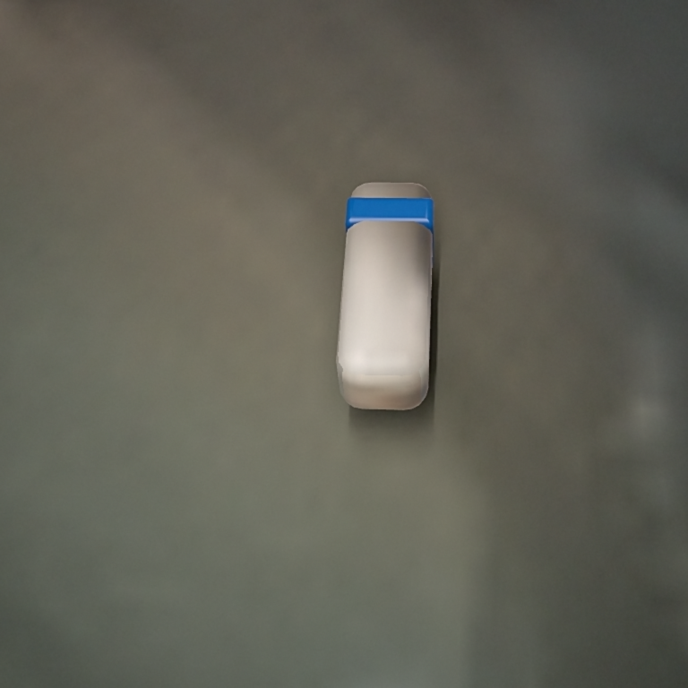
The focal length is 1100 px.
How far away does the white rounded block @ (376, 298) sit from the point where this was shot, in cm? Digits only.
22.9
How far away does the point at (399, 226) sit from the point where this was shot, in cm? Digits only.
23.9
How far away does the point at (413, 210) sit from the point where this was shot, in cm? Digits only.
24.0
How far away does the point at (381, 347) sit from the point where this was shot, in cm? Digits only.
22.2
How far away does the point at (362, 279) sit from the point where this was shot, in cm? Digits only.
23.1
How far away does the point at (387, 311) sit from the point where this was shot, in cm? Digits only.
22.7
